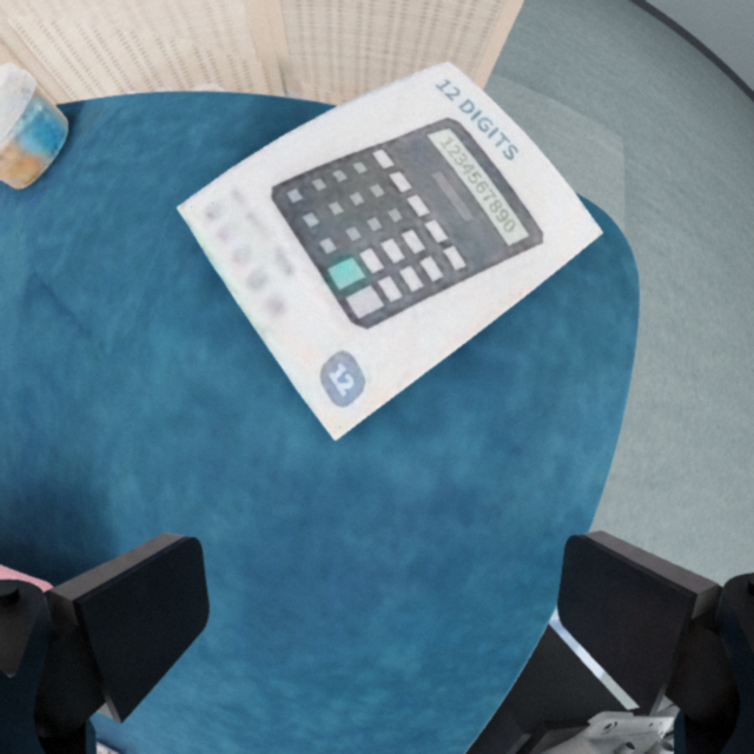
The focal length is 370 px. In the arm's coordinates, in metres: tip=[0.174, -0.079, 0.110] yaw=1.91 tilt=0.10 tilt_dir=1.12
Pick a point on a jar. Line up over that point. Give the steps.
Jar: at (34, 156)
Spot straight below the gripper: (365, 479)
Offset right in the picture ≈ -0.227 m
Offset up in the picture ≈ 0.197 m
Picture right, in the arm's axes = (cos(yaw), sin(yaw)) = (cos(1.91), sin(1.91)) = (-0.333, 0.943)
Picture up, in the arm's axes = (-sin(yaw), cos(yaw)) = (-0.943, -0.333)
Move = offset right · picture right + offset up · picture up = -0.227 · (-0.333, 0.943) + 0.197 · (-0.943, -0.333) = (-0.110, -0.280) m
New position = tip + move = (0.174, -0.079) + (-0.110, -0.280) = (0.064, -0.359) m
Length of the move = √((-0.110)² + (-0.280)²) = 0.301 m
Lined up before the move (within 0.02 m)? 0.301 ≥ 0.02, so no
